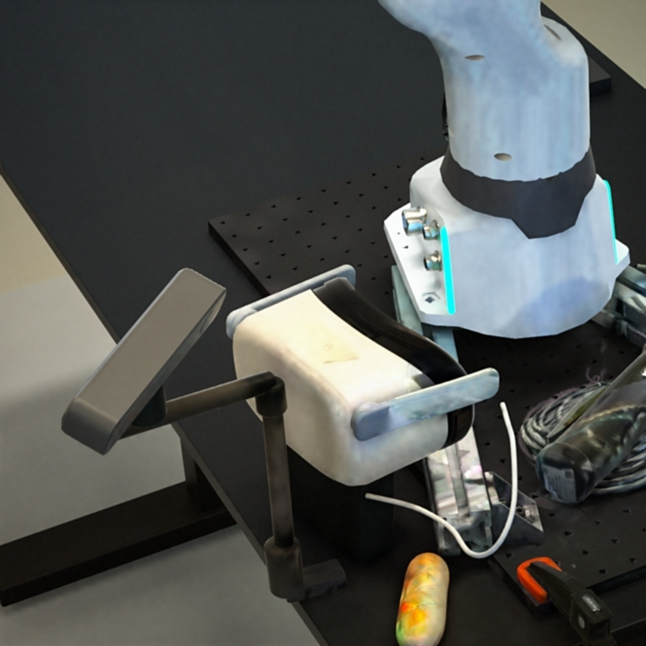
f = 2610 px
Q: The spot at pixel (236, 583) — depth?
(A) 307 centimetres
(B) 1442 centimetres
(C) 666 centimetres
A: (A)
Q: How much distance lies between the headset at pixel (416, 393) and the toy loaf at pixel (416, 597), point to point?
(A) 7 centimetres
(B) 15 centimetres
A: (B)
Q: How much deeper does the spot at pixel (308, 4) sit in the image than the headset at pixel (416, 393)?
(A) 35 centimetres
(B) 53 centimetres
(C) 82 centimetres
(D) 23 centimetres
A: (C)
Q: The spot at pixel (628, 638) is how far from the white cable at pixel (486, 554)?
(A) 14 centimetres
(B) 8 centimetres
A: (A)
Q: Camera-to-white cable at pixel (486, 554) range?
(A) 259 centimetres
(B) 128 centimetres
(C) 182 centimetres
A: (C)
Q: Tell me the distance from the camera to the toy loaf at pixel (416, 597).
(A) 189 centimetres
(B) 269 centimetres
(C) 384 centimetres
A: (A)
Q: What is the distance between the camera and the spot at pixel (333, 188)?
(A) 357 centimetres
(B) 539 centimetres
(C) 157 centimetres
(D) 237 centimetres
A: (D)
